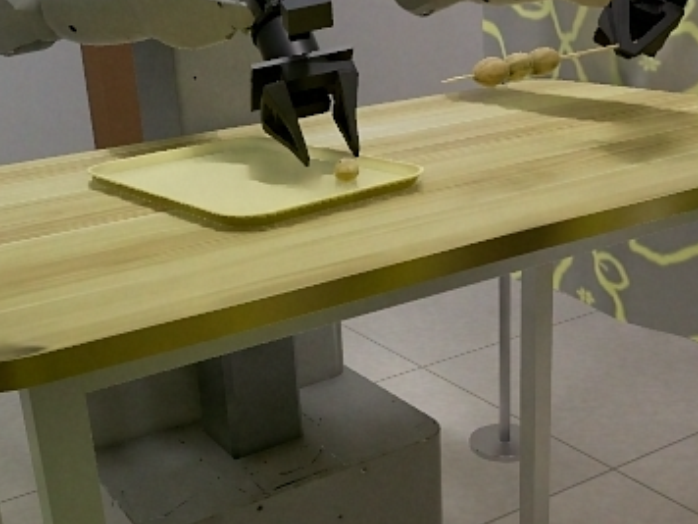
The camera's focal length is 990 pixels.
1. What's the camera depth reading for the yellow tray near <222, 179>? I need it in feet. Reply in plain English.
The yellow tray near <222, 179> sits about 3 ft away.
2. Give the depth of pixel <422, 415> relative to the camera. I need it in feet. Reply in plain English.
5 ft.
3. Which is farther away in this picture, pixel <242, 415> or pixel <253, 256>? Reply in plain English.
The more distant is pixel <242, 415>.
4. What's the camera's distance to pixel <4, 309>? I need it in feet. Reply in plain English.
Looks like 2 ft.
